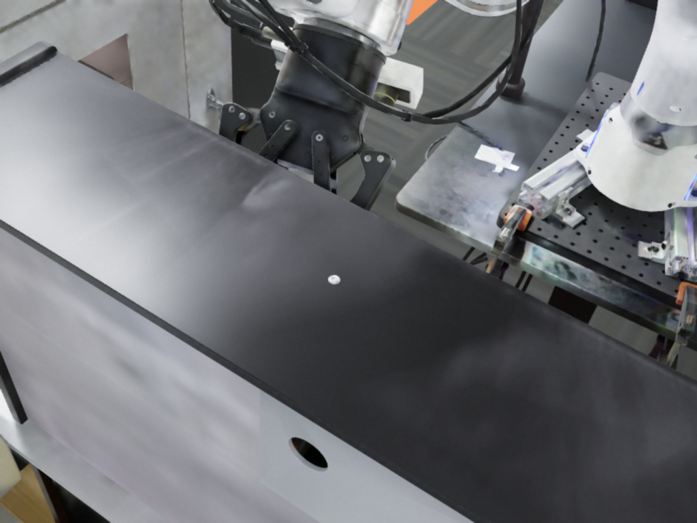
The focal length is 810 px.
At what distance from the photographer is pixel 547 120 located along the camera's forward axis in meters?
1.36

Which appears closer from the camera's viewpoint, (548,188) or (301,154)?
(301,154)

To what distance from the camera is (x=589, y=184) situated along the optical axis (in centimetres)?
122.6

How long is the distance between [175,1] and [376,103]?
2.616 ft

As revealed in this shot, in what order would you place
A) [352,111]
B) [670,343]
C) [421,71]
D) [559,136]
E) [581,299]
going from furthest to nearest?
1. [559,136]
2. [581,299]
3. [670,343]
4. [421,71]
5. [352,111]

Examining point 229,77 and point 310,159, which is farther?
point 229,77

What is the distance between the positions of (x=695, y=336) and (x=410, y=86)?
0.62 metres

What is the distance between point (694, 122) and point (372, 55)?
1.986 ft

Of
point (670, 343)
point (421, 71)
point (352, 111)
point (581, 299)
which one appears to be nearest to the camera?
point (352, 111)

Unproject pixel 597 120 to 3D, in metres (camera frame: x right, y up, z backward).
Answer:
(0.413, 0.234, -1.348)

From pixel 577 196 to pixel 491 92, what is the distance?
0.29 m

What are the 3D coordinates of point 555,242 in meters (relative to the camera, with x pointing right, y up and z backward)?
(0.290, 0.027, -1.144)

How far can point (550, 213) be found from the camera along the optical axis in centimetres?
118.4

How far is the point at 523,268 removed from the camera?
3.761 feet

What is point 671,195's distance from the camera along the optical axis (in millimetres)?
1119

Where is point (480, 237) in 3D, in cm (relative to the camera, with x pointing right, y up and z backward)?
(18.8, 3.4, -116.4)

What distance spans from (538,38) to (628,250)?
1.855 ft

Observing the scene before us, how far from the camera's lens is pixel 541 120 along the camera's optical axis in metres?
1.36

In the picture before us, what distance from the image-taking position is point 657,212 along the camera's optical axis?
120.6cm

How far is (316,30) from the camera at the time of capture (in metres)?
0.59

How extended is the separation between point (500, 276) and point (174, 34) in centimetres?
64.1

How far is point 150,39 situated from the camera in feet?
4.12

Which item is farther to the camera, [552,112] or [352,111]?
[552,112]
